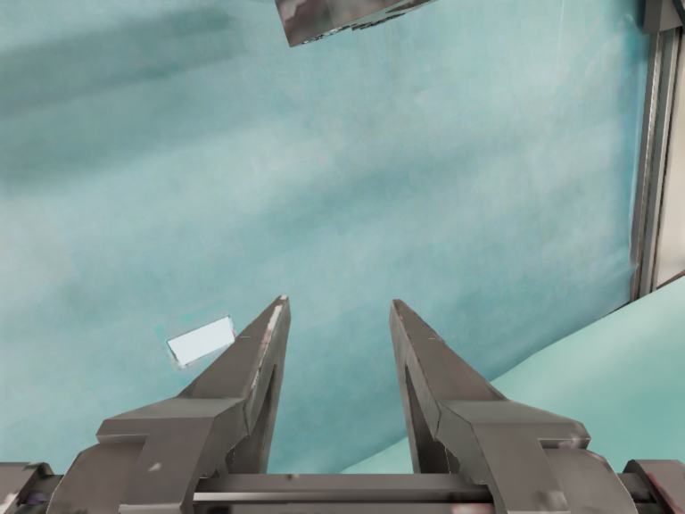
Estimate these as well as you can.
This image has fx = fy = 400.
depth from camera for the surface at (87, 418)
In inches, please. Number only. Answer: 9.1
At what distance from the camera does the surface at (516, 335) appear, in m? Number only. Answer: 0.388
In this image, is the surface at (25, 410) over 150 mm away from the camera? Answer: Yes.
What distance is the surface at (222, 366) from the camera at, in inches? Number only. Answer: 4.5
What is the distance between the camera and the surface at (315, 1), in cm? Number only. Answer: 8.2
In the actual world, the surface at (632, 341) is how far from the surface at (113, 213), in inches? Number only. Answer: 19.1
